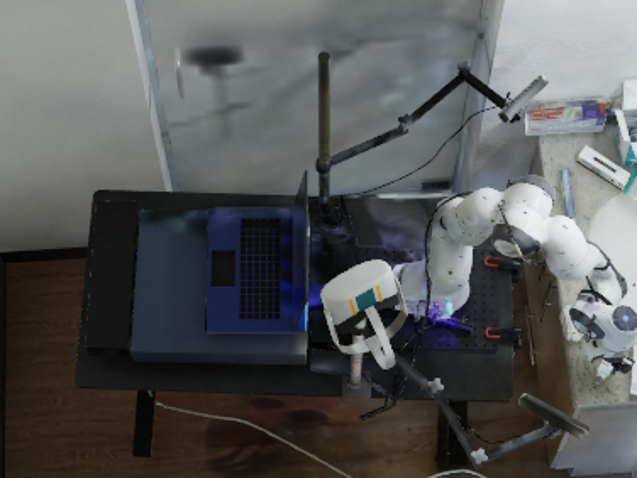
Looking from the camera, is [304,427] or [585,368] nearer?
[585,368]

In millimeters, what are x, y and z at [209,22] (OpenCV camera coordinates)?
(-304, -600, 4580)

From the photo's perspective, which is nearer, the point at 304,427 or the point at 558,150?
the point at 558,150

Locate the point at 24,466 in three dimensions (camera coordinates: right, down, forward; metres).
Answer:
(-0.953, 0.739, 5.341)

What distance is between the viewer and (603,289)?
427.1 centimetres

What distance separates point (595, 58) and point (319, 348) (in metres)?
1.115

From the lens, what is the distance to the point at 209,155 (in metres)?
5.332

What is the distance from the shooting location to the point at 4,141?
15.780 ft

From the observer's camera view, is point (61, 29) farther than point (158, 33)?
No

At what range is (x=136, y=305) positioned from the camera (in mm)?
4600

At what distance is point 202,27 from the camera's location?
15.100ft

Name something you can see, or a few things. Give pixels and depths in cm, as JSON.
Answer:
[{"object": "laptop", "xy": [239, 272], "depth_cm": 458.3}, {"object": "open box", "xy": [636, 92], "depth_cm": 471.2}, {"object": "headset", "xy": [361, 287], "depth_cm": 389.3}]

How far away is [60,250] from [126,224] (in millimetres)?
899

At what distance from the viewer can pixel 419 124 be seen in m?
5.237

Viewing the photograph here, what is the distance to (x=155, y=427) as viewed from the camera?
539.1 cm

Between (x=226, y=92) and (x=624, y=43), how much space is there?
1.195 meters

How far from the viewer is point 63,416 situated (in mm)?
5409

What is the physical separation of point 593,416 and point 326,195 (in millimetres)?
988
